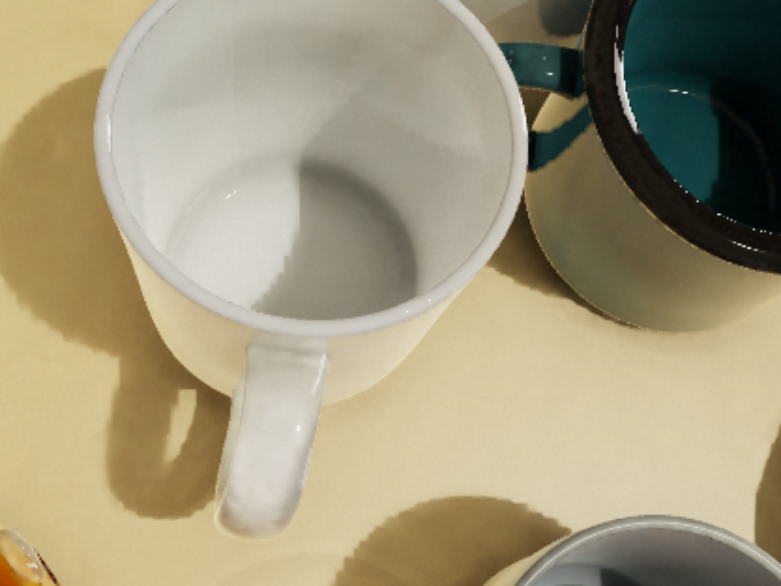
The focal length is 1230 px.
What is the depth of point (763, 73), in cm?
38.4
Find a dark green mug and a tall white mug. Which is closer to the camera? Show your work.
Dark green mug: at (658, 199), depth ≈ 29.7 cm
Tall white mug: at (287, 154), depth ≈ 38.1 cm
Compare the depths: 29.7 < 38.1
Closer: dark green mug
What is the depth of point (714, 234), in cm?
29.5
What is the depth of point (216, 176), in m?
0.38
